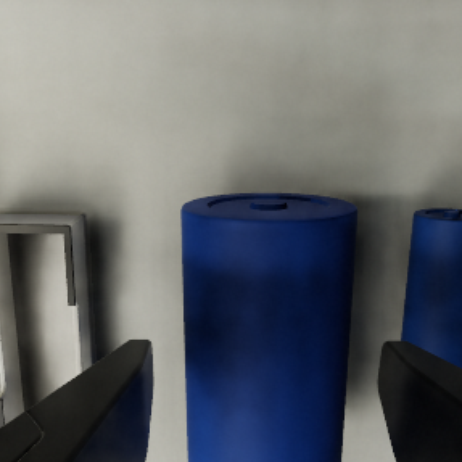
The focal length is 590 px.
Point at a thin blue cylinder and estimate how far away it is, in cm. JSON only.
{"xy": [448, 282], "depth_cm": 11.8}
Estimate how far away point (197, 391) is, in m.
0.11
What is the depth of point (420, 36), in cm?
11.7
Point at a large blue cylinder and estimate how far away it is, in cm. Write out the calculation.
Location: (293, 372)
Edge pixels: (185, 355), (349, 355)
Apparent span = 349 - 185 = 164 px
Actual span ~ 3.1 cm
Distance from the camera = focal length * actual span / apparent span = 590 * 3.1 / 164 = 11.2 cm
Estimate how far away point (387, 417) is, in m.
0.11
